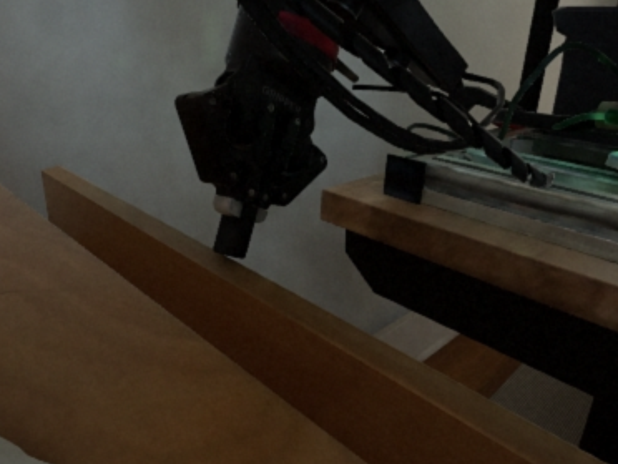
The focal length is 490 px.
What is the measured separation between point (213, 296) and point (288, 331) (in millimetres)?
72

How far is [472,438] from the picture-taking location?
201 millimetres

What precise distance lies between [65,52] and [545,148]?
21.46 inches

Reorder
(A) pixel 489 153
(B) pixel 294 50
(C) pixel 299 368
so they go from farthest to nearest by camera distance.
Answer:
(C) pixel 299 368 → (A) pixel 489 153 → (B) pixel 294 50

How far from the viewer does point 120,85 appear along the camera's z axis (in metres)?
0.60

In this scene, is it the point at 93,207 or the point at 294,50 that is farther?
the point at 93,207

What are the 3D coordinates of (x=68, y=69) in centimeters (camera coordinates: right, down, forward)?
(-27.1, -18.5, 55.7)

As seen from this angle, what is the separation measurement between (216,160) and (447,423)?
7.60 inches

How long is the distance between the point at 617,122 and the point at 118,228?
16.58 inches

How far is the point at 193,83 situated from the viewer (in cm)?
66.8

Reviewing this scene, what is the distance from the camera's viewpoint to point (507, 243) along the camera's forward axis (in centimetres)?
34.8

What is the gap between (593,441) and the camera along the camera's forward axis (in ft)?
1.13

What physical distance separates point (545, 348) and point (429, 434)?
0.575ft

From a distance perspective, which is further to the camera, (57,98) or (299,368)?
(57,98)

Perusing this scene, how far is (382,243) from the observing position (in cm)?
43.1

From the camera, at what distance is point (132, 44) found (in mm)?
595

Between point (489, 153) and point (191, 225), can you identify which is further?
point (191, 225)

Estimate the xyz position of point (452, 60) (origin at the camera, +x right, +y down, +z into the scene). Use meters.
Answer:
(0.099, -0.118, 0.327)

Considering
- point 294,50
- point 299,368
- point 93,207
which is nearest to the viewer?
point 294,50

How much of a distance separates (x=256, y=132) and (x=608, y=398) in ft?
0.97

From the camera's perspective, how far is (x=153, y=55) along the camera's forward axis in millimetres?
618

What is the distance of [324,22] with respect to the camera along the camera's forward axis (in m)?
0.19

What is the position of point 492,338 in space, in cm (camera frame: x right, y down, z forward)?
(14.4, 8.3, 37.7)
